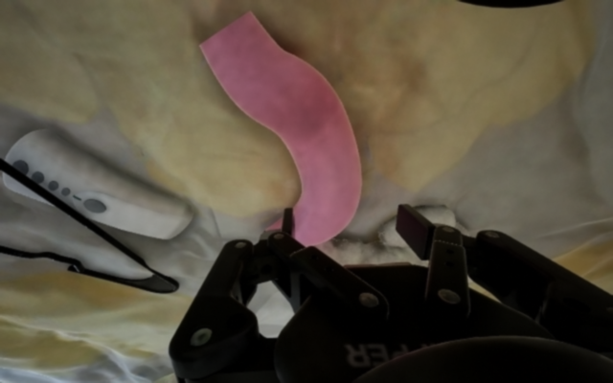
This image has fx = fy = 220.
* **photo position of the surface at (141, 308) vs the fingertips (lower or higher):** lower
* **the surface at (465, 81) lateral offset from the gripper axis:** 8.3cm to the right
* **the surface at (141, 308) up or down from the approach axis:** down
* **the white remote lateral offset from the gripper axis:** 19.9cm to the left
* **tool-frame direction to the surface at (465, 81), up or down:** up
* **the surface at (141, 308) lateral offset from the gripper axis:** 27.0cm to the left
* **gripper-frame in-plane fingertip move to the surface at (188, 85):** 11.0cm to the left, then 9.0cm up
